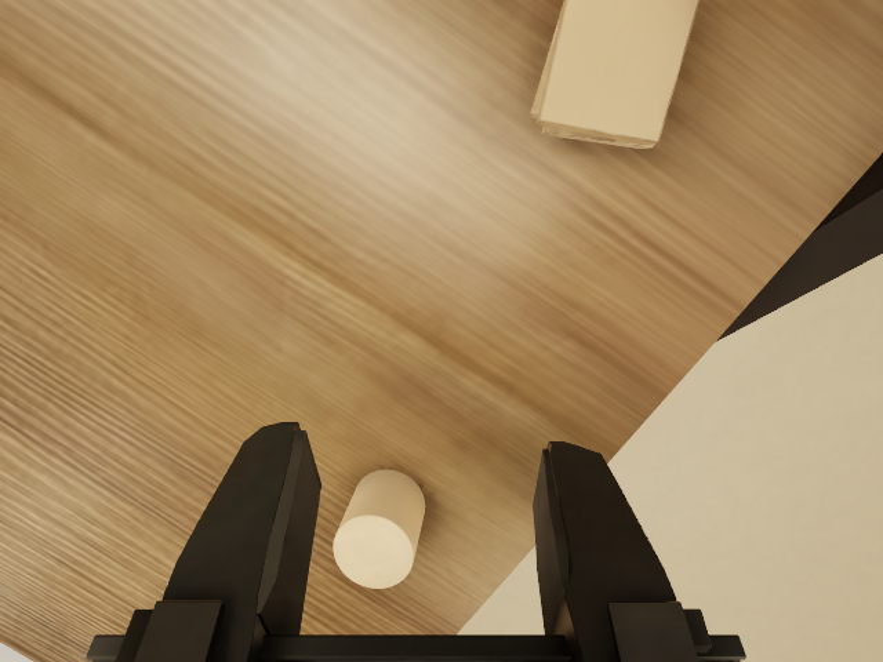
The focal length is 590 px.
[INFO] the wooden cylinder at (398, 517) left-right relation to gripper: left
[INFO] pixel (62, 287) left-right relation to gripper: left
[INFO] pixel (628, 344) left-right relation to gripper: right
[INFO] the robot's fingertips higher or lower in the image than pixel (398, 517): higher
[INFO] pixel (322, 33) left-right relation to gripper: left
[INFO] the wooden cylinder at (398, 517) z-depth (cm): 20
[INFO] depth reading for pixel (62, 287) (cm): 22
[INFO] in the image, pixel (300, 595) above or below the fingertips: below
